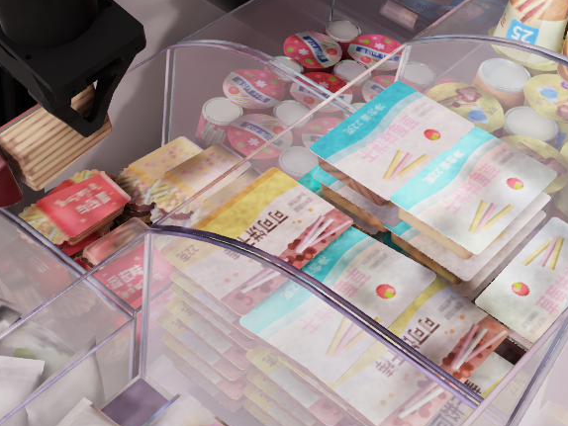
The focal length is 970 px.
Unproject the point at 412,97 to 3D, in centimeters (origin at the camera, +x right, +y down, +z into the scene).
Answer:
(10.3, -9.4, 79.4)

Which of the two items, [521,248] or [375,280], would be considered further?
[521,248]

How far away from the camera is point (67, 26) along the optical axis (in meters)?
0.533

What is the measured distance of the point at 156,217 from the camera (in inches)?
37.49

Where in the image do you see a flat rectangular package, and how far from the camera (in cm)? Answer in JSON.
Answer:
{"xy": [472, 174], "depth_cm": 73.9}

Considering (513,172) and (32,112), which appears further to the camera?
(513,172)

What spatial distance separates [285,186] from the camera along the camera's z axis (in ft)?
2.312

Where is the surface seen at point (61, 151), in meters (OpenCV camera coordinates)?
(-0.145, -0.040, 0.628)

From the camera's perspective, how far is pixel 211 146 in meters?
1.002

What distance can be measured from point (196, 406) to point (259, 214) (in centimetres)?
14.2

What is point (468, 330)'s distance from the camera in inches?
25.18

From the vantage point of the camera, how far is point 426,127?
0.771 meters

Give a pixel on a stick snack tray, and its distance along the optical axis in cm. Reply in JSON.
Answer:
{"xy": [21, 148], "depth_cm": 60.3}

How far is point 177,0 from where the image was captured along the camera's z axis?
2.490 metres

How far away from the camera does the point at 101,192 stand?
0.937 metres

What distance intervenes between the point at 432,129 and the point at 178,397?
0.936 ft

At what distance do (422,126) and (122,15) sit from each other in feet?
0.982

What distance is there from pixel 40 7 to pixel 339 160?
285 millimetres

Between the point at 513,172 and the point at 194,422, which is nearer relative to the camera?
the point at 194,422
